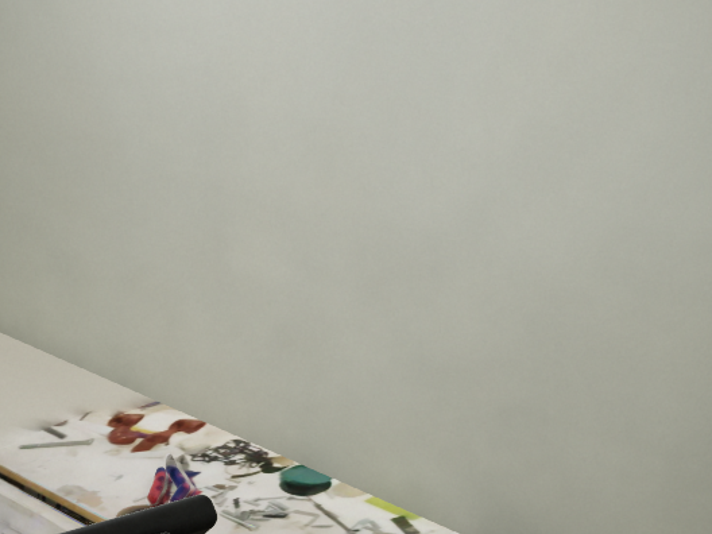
the spot at <213, 521> range from camera:
1.35 m
the spot at <177, 517> range from camera:
1.33 m
the spot at <64, 521> range from camera:
2.36 m
